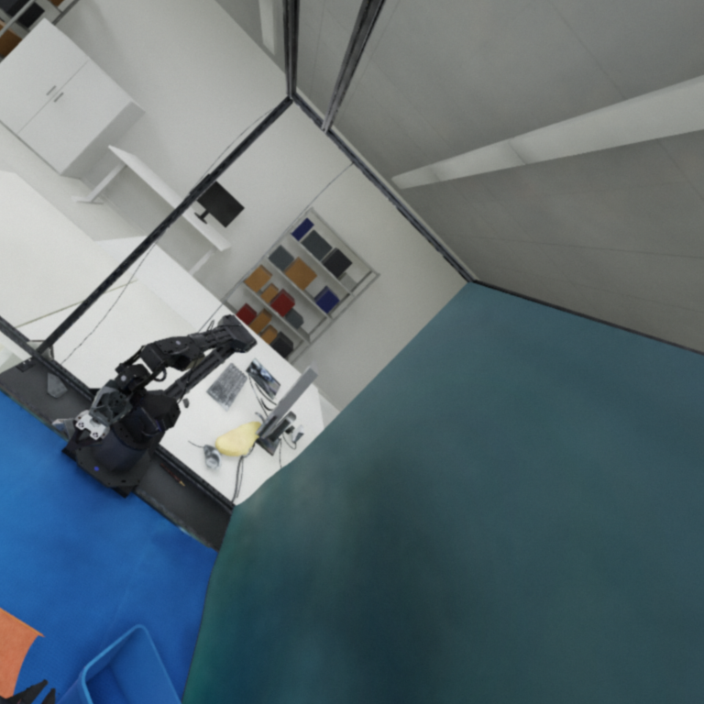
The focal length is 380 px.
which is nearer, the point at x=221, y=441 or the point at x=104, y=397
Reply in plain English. Weighing the point at x=221, y=441 against the point at x=104, y=397 for camera distance, the nearer is the point at x=104, y=397.
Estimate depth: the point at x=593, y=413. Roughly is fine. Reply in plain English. Relative to the camera, the point at x=593, y=413 sits at a depth of 59 cm.
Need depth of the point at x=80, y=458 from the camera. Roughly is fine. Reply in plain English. The depth of the point at x=80, y=458 is 92 cm.
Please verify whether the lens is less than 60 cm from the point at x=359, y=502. No.
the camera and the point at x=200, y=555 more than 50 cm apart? Yes.
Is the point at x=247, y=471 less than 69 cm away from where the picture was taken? No.
